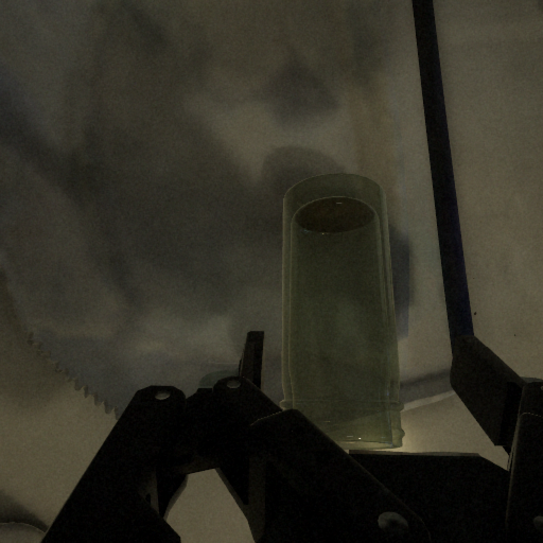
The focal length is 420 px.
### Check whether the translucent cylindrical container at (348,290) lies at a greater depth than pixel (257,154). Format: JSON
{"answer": false}

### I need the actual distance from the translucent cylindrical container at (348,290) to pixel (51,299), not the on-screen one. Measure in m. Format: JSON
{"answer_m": 0.117}

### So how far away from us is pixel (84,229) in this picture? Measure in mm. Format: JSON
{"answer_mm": 194}

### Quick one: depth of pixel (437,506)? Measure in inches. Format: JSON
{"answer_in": 3.2}

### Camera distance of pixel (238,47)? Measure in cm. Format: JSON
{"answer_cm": 20.4}

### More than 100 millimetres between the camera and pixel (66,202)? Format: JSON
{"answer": true}

